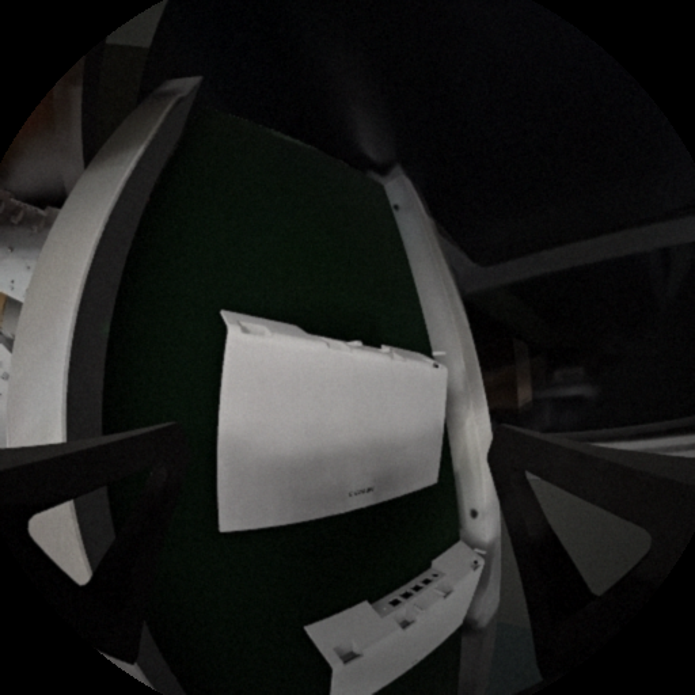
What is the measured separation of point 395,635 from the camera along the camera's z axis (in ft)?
0.433

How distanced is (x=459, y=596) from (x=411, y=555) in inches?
3.67

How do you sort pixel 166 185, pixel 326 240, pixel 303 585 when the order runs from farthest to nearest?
1. pixel 326 240
2. pixel 166 185
3. pixel 303 585

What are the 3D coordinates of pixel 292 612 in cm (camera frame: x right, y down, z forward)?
(-4.2, 20.1, 13.2)

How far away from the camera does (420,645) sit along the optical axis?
6.07 inches

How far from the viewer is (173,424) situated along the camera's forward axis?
69mm

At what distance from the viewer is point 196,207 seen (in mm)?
193

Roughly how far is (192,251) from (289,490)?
0.632 ft

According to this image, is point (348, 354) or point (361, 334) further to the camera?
point (361, 334)

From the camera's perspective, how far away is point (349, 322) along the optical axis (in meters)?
0.264

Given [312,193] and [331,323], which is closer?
[331,323]

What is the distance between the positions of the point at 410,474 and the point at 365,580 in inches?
4.41

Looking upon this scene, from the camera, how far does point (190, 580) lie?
0.106m

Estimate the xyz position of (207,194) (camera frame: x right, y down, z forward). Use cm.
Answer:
(-13.2, -14.3, 20.3)

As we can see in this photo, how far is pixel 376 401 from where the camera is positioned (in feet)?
0.704

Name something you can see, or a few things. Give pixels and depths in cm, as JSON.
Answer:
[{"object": "white plastic housing", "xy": [297, 440], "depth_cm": 17.0}]

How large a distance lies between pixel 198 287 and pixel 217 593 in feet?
0.721

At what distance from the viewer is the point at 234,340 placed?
14.9 cm
